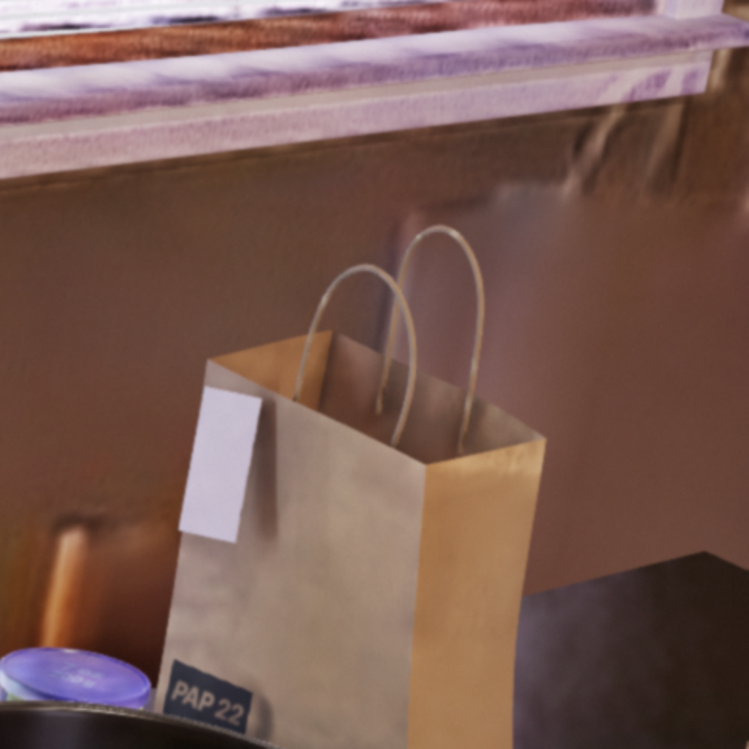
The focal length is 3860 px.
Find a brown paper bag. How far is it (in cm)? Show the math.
Location: (290, 587)
Opposite edges: (182, 512), (529, 544)
Apparent size = √((529 − 182)² + (544 − 512)²) = 348 px
Physical size ≈ 22.4 cm
Distance from the camera = focal length × physical size ÷ apparent size = 3860 × 22.4 ÷ 348 = 248.5 cm
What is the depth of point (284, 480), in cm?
248.9
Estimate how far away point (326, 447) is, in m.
2.45
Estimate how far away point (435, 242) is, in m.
3.66
